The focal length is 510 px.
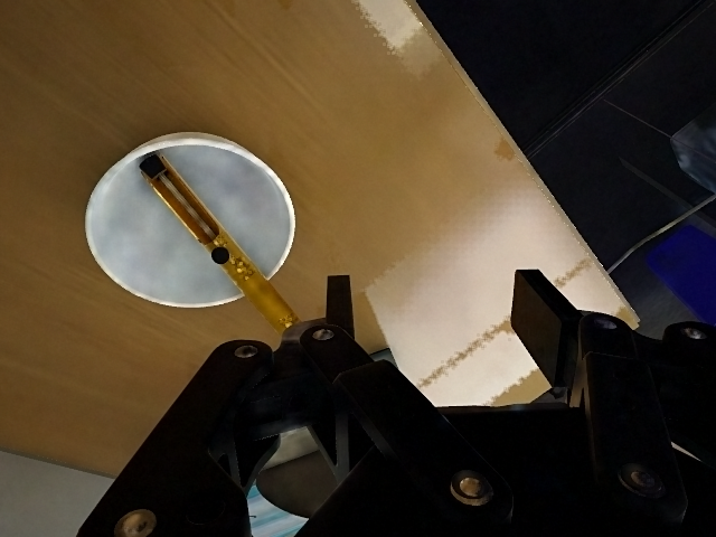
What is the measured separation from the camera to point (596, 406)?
0.296 ft

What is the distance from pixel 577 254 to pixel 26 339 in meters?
0.53

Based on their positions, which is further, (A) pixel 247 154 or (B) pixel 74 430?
(B) pixel 74 430

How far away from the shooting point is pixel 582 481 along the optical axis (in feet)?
0.27

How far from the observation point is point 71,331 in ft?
1.41

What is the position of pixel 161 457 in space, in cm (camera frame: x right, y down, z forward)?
(-3.3, 3.2, 8.6)

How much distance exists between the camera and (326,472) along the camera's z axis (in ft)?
1.92

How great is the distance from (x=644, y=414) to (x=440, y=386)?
55.0 cm

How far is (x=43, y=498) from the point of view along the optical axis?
510 millimetres

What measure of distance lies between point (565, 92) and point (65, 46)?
1.32m

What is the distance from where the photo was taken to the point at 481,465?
77 mm

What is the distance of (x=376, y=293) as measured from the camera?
1.632 feet

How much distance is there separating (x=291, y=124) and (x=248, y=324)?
199 millimetres

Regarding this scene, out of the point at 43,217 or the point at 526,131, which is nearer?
the point at 43,217

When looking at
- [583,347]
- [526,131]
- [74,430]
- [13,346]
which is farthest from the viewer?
[526,131]

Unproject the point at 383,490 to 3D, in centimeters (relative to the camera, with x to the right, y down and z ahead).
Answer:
(0.4, 3.6, 8.1)

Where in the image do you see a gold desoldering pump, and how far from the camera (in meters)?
(199, 223), 0.343 meters

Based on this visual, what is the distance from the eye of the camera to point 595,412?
0.292ft
